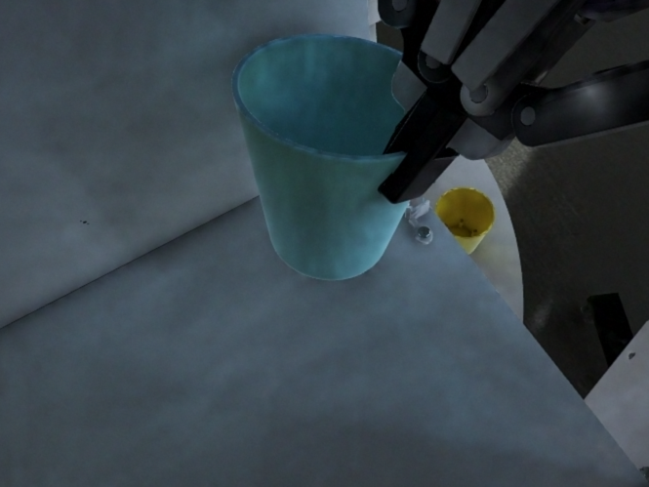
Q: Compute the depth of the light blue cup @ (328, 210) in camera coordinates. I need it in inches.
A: 6.3 inches
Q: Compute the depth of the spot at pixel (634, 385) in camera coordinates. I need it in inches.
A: 13.7 inches
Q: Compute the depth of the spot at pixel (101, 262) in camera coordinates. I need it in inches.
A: 10.4 inches
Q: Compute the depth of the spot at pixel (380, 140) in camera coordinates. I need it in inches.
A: 8.2 inches
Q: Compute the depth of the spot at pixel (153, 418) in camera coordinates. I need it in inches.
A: 9.1 inches
